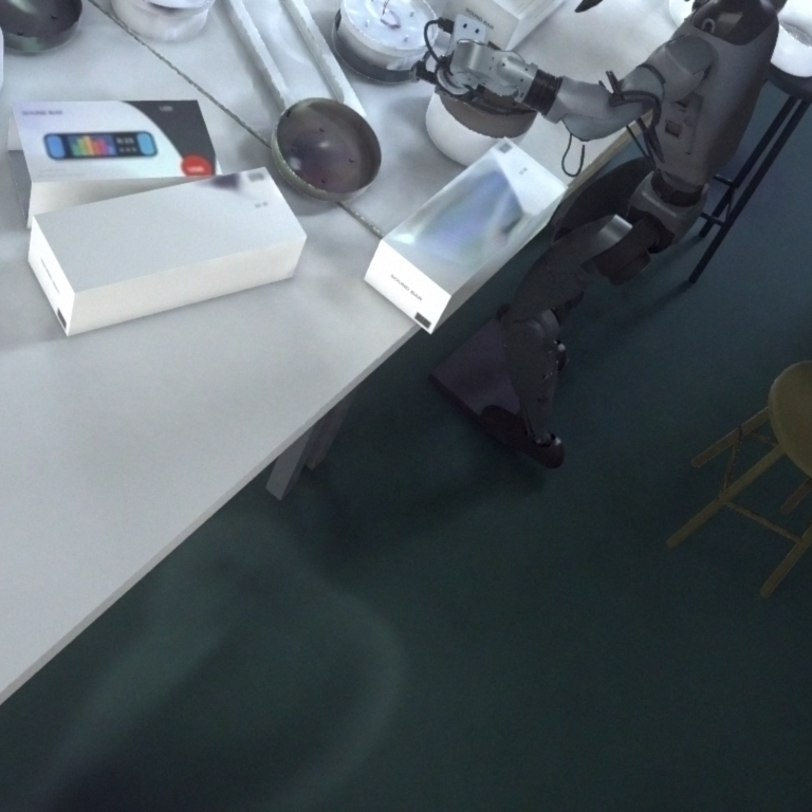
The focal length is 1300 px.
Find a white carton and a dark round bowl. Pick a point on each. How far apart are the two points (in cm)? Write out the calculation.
White carton: pixel (499, 188), depth ≈ 206.5 cm
Dark round bowl: pixel (310, 149), depth ≈ 206.7 cm
Gap in the image plane ≈ 30.7 cm
Depth gap = 206.7 - 206.5 = 0.2 cm
Distance = √(gap in the image plane² + depth gap²) = √(30.7² + 0.2²) = 30.7 cm
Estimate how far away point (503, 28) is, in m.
2.34
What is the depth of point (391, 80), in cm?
223.6
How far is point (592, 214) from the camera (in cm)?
261.0
